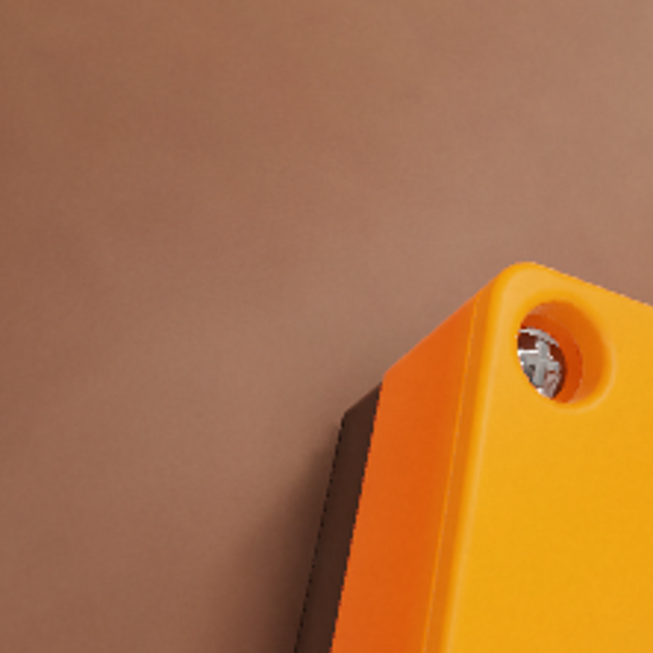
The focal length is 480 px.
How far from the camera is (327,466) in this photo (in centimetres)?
9.2

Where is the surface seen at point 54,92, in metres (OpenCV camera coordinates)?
(-0.046, -0.039, 0.112)

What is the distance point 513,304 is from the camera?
0.118 feet

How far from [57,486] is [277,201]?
2.69 inches

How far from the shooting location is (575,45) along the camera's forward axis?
0.473 ft

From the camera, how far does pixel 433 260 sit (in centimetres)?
11.2

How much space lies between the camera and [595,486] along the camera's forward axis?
0.103 ft

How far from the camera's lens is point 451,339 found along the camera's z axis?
4.3 centimetres

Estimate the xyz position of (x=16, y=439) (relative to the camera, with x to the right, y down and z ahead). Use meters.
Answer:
(-0.048, 0.022, 0.088)

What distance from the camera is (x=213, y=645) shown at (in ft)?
0.258

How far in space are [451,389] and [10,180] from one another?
0.313ft

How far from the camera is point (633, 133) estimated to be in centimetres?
13.8

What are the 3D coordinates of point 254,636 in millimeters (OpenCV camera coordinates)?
(-11, 58, 80)

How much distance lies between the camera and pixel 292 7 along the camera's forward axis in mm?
129
